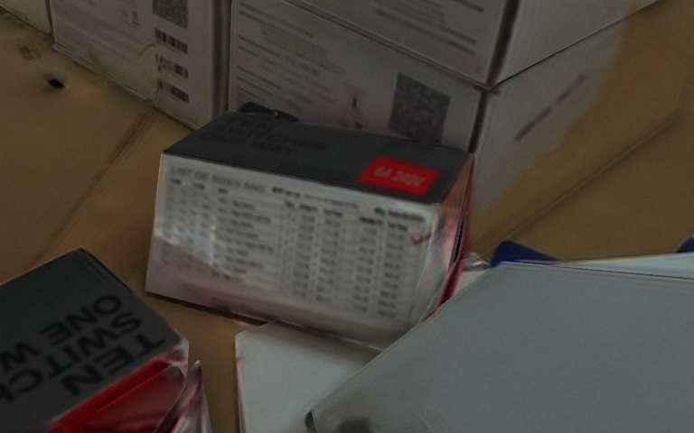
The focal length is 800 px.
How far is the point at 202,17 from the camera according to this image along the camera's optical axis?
1.122ft

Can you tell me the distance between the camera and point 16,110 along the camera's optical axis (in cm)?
37.7

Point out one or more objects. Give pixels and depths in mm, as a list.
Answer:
- grey red carton [249,195]: 266 mm

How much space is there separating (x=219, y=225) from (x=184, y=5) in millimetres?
123

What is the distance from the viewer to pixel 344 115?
1.051 feet

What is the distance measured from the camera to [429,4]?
26.4 centimetres

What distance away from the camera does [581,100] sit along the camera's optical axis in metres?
0.331

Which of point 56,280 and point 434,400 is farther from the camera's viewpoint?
point 56,280

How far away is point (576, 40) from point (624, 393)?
0.158 m

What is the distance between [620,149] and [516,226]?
0.285ft

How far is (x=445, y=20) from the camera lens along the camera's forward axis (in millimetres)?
263

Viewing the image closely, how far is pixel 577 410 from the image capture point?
17.5 cm

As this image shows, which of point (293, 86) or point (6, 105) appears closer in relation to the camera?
point (293, 86)

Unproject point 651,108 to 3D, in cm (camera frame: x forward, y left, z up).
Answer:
(39.4, -15.0, 5.3)

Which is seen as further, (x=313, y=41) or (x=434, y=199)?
(x=313, y=41)

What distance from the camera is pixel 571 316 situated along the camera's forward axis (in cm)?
22.2

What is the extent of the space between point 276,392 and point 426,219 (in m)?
0.072

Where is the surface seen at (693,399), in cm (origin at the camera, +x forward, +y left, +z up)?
(16.3, -7.1, -3.7)
